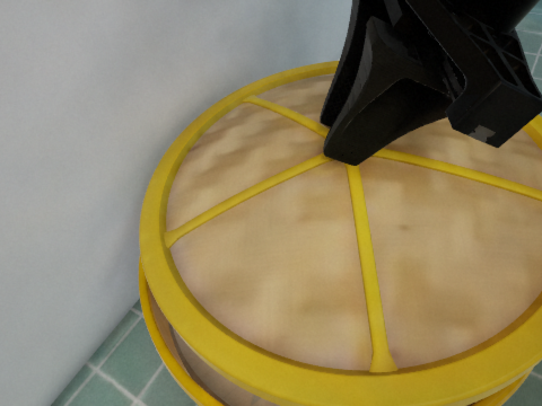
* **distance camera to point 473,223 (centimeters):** 19
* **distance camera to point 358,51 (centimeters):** 19
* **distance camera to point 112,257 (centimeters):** 28
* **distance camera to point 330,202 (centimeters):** 21
